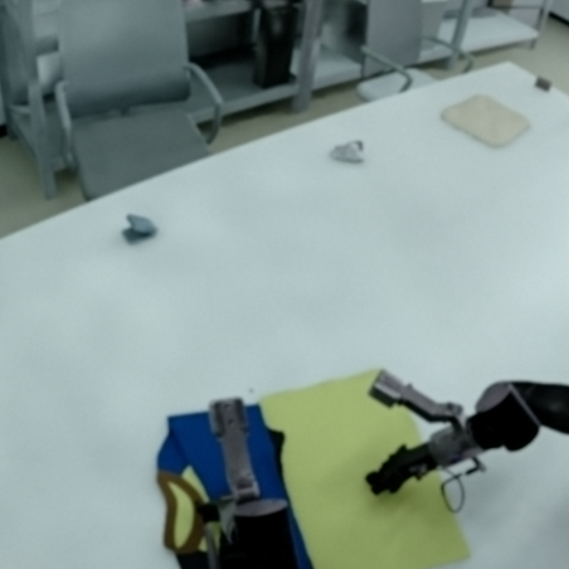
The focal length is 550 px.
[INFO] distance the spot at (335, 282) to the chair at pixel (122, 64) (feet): 4.0
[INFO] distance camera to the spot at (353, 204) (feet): 4.3
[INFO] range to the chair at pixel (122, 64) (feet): 5.9
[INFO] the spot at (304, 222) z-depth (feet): 4.1
